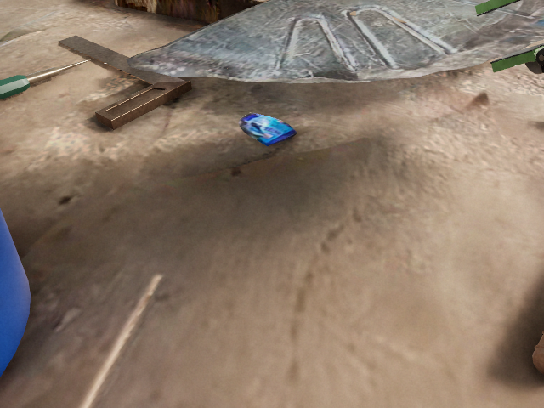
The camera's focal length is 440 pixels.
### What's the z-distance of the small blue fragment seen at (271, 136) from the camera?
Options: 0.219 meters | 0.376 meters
0.376 meters

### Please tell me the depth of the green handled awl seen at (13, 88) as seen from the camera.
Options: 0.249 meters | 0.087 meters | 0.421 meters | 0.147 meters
0.421 meters

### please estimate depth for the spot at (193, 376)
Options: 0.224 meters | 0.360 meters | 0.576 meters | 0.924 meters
0.224 meters

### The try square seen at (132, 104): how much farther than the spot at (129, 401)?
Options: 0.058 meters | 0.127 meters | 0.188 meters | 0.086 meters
0.188 meters

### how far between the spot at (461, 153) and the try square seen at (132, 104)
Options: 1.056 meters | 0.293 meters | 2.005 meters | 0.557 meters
0.293 meters

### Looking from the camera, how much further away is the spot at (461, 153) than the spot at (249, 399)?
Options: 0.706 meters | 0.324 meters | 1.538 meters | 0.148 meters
0.148 meters

